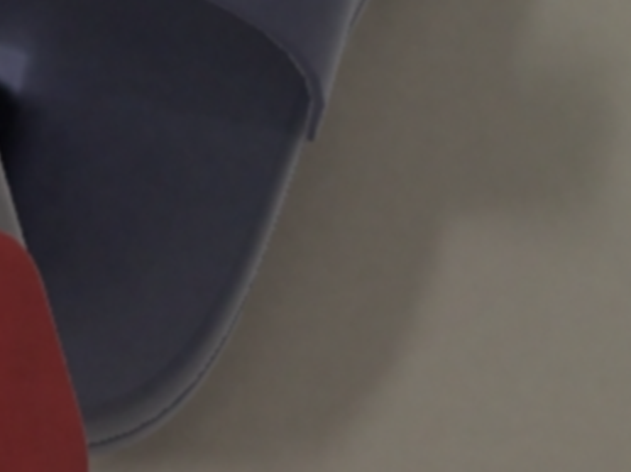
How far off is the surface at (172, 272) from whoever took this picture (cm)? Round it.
Approximately 27cm.
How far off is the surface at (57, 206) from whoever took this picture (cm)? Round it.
Close to 28cm.
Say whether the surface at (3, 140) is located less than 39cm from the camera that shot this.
yes
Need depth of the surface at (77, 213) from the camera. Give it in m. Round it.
Maybe 0.28m.
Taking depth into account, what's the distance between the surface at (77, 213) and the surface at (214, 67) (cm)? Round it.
Approximately 4cm.
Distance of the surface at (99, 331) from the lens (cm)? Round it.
Roughly 27cm from the viewpoint.
